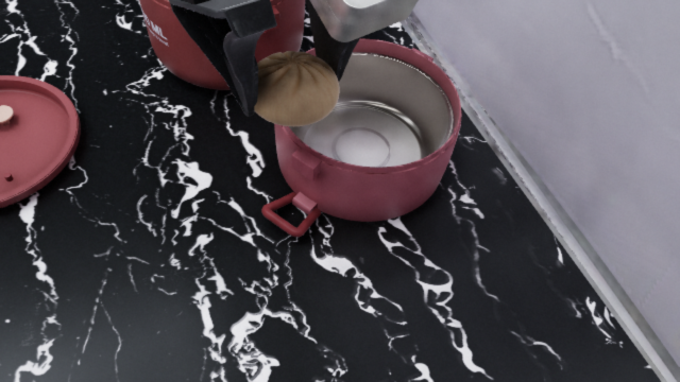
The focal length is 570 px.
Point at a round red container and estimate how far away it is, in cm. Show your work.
Position in the image: (381, 103)
Edge pixels: (282, 230), (442, 70)
Apparent span = sqrt((442 - 282)^2 + (230 - 70)^2) = 226 px
True span: about 18.7 cm
Distance = focal length * true span / apparent span = 570 * 18.7 / 226 = 47.2 cm
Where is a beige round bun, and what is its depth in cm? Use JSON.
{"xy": [307, 97], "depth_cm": 34.4}
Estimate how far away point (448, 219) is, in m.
0.457
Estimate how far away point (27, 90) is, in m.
0.505
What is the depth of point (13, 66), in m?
0.527
